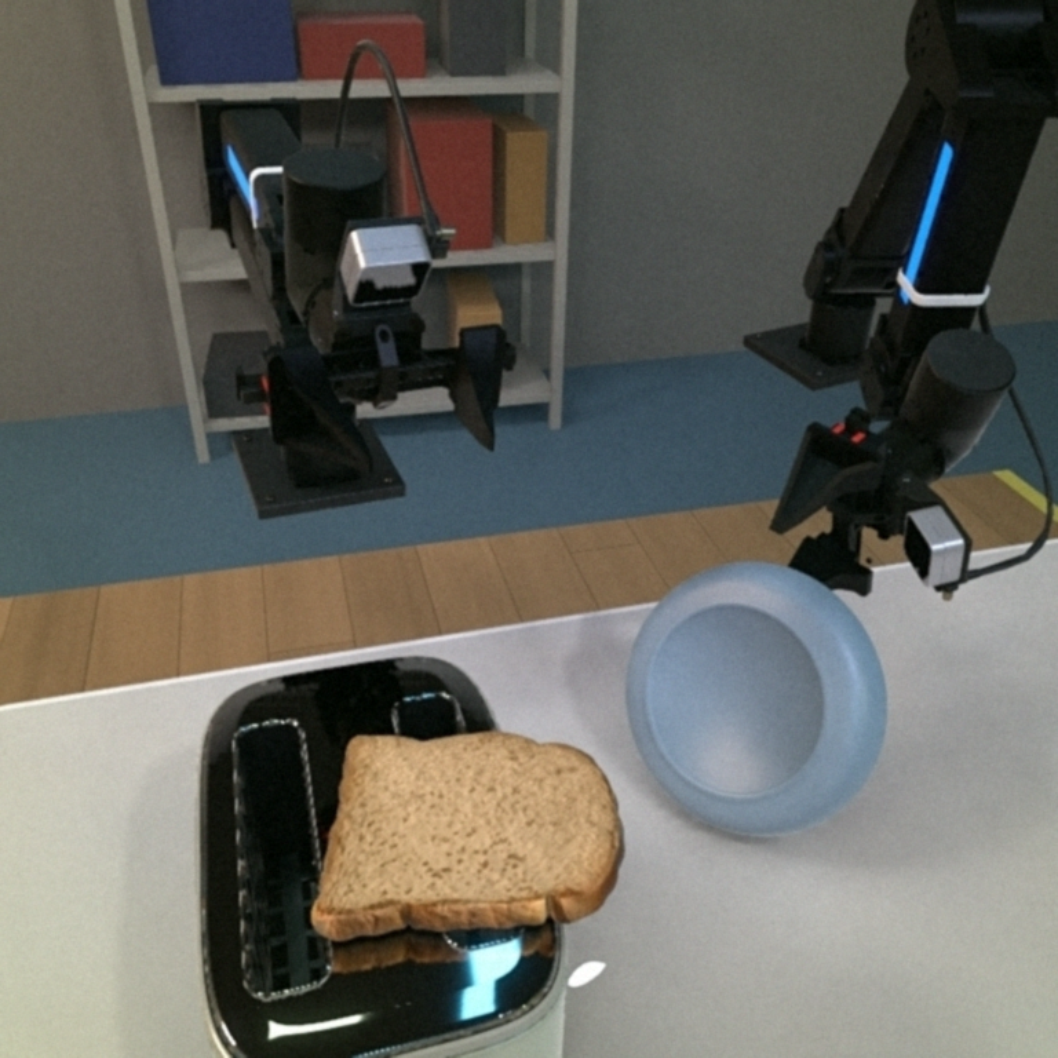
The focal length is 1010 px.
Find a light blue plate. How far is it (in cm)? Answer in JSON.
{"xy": [736, 711], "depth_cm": 75.3}
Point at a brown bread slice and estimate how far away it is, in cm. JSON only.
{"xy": [385, 857], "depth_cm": 50.7}
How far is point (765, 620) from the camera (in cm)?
74.5
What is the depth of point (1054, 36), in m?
0.664
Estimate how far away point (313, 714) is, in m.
0.625
